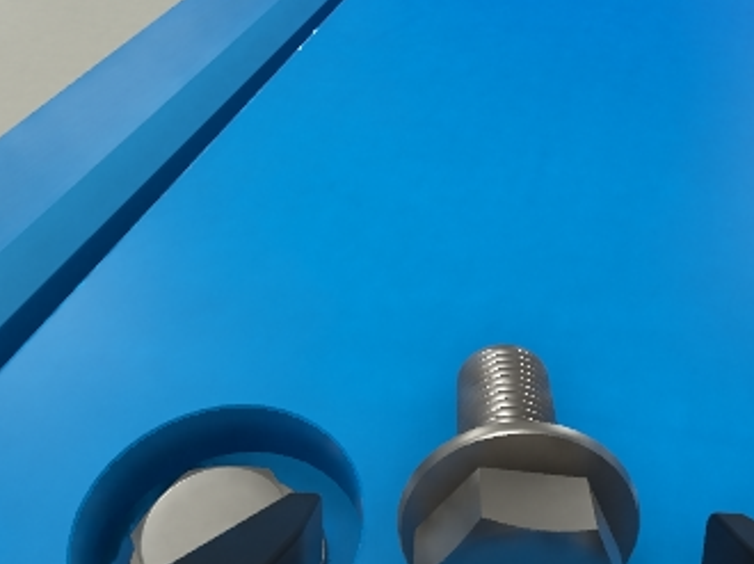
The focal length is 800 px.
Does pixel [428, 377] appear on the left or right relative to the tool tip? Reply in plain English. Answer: left
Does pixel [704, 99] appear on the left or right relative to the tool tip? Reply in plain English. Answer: right
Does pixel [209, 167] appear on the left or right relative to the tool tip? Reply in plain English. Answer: left
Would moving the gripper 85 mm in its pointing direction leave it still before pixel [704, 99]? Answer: Yes
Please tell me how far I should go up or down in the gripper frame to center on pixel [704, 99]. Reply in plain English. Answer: It's 57 mm up in the gripper's frame.
